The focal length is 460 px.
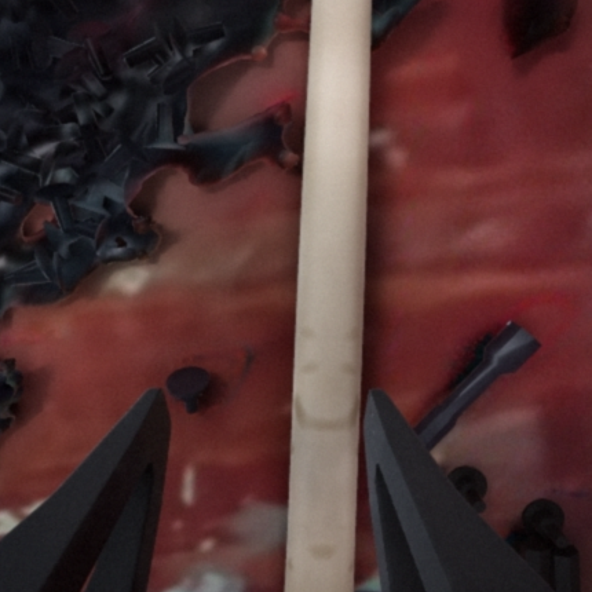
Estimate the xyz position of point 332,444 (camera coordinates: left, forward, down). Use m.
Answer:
(-0.011, 0.139, 0.044)

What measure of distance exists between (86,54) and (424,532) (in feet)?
0.466

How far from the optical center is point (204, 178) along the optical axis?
0.141m

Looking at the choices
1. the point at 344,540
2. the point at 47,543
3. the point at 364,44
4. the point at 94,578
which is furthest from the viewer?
the point at 344,540

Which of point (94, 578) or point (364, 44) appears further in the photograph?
point (364, 44)

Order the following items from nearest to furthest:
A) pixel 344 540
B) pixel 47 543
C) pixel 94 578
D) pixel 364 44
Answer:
pixel 47 543 < pixel 94 578 < pixel 364 44 < pixel 344 540

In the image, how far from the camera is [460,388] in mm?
149

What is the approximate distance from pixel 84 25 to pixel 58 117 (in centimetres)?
2.6

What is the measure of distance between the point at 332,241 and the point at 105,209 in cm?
7.0

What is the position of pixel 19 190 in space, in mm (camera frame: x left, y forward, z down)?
(86, 142, -33)

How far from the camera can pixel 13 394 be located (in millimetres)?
148

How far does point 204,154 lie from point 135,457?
9.2 cm

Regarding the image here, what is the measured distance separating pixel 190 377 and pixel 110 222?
55mm

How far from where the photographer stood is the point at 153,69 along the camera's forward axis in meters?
0.130

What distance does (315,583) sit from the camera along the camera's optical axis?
14.6cm

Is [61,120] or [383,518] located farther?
[61,120]

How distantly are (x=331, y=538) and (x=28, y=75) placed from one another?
0.537ft

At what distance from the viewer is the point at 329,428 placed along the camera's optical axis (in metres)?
0.138

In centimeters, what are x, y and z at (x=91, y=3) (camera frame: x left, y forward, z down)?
(6.0, 13.1, -8.5)

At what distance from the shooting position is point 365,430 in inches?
4.21

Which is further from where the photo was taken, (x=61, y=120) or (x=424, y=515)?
(x=61, y=120)

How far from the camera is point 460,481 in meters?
0.157

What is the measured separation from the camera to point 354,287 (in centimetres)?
13.3
